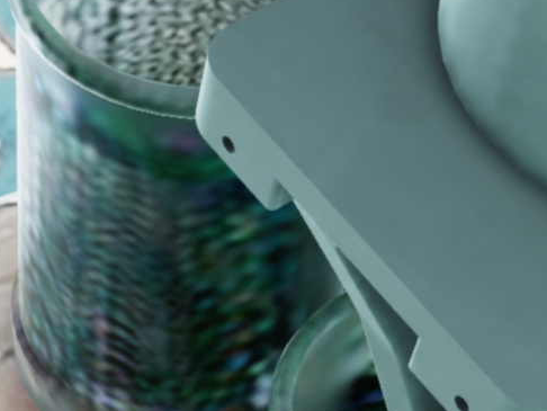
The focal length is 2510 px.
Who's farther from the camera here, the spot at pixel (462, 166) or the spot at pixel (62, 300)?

The spot at pixel (62, 300) is farther.

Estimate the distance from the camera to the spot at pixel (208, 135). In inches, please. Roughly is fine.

The spot at pixel (208, 135) sits about 12 in away.

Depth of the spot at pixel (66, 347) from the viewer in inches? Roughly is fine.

Somewhere near 18 in.

